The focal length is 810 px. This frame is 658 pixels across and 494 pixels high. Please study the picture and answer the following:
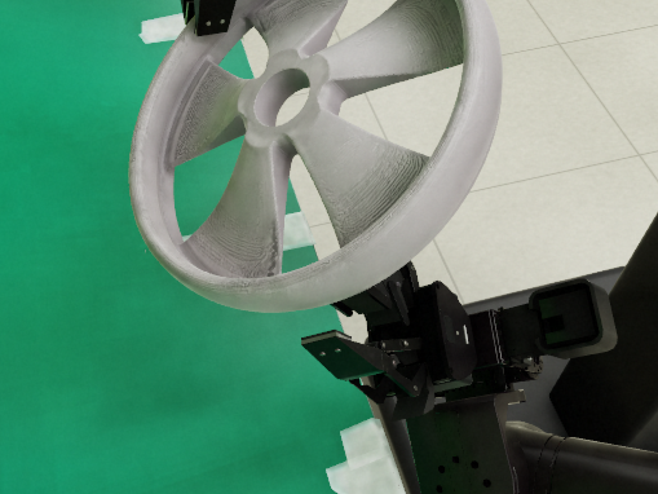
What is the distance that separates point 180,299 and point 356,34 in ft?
1.38

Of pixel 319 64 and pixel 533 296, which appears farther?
pixel 533 296

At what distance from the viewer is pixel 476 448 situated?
0.62m

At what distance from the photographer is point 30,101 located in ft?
3.42

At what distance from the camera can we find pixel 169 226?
61.9 cm

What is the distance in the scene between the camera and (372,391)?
583mm

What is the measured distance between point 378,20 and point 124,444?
1.555 ft

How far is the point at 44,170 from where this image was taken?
97.6 cm

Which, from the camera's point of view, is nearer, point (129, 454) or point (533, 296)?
point (533, 296)

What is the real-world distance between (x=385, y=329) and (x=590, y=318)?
14.6 cm

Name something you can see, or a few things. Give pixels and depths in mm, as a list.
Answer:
- gray wheel (362, 208): 522 mm

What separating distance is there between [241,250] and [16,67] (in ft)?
2.23

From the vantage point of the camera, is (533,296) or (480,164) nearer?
(480,164)

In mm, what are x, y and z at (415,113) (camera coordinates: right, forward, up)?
(233, 2192, 362)

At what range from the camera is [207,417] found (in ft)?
2.64

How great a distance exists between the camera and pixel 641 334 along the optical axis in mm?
1117

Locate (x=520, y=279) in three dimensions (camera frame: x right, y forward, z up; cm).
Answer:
(43.6, 189.9, -7.4)

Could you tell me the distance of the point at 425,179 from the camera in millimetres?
469
